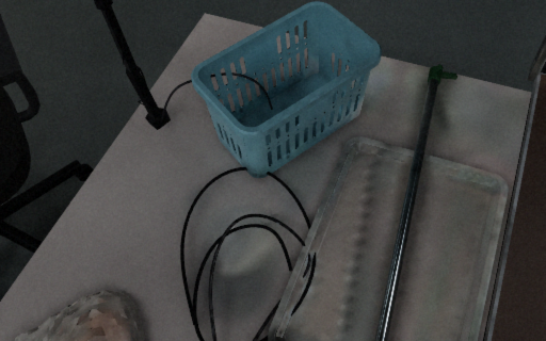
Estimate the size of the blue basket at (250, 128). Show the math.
Real size ~ 29.9 cm
Opposite edges: (216, 131), (365, 32)
Apparent size = sqrt((365 - 216)**2 + (131 - 32)**2) = 179 px
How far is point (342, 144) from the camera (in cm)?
98.7
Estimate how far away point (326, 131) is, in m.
0.982
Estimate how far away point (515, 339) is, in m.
0.775
